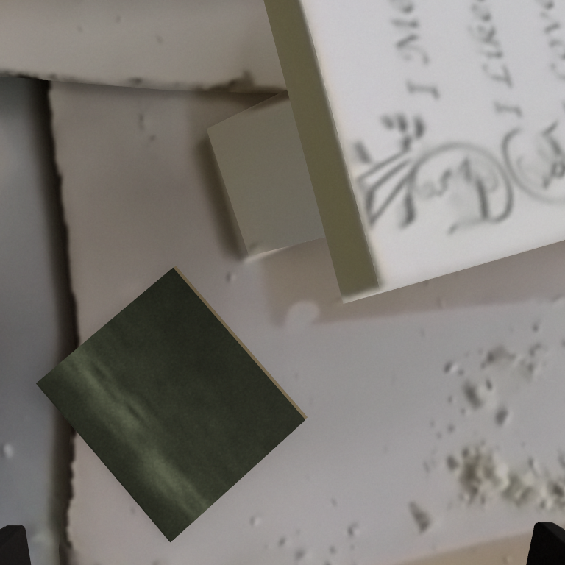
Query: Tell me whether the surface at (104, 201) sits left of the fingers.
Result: yes
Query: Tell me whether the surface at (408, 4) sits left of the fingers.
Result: no
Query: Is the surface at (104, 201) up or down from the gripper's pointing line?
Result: It's up.
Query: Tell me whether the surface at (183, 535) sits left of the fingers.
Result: yes
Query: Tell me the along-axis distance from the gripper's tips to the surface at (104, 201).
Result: 15.0cm from the fingertips.
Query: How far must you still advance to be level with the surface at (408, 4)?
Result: Around 9.4cm forward.
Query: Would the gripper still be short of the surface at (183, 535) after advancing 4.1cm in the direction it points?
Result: yes
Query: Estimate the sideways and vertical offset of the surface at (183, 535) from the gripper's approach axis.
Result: It's 3.5cm left and 8.5cm down in the gripper's frame.
